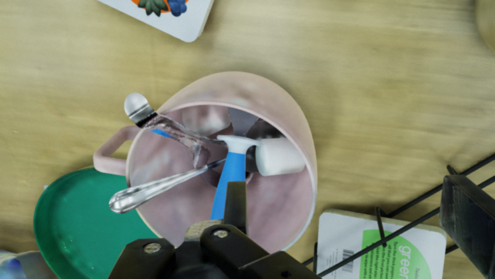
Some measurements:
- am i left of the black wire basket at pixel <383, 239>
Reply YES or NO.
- YES
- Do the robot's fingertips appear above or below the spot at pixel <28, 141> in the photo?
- below
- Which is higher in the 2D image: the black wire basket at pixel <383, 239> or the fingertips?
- the fingertips
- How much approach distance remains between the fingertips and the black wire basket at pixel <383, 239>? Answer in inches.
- 4.5 in
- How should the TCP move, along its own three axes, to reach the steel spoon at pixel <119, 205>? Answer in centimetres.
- left: 12.3 cm; down: 5.4 cm; forward: 8.7 cm
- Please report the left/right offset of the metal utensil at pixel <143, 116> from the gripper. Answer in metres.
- left: 0.097 m
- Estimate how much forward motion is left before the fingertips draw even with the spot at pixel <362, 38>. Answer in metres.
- 0.149 m
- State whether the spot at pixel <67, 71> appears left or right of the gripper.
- left
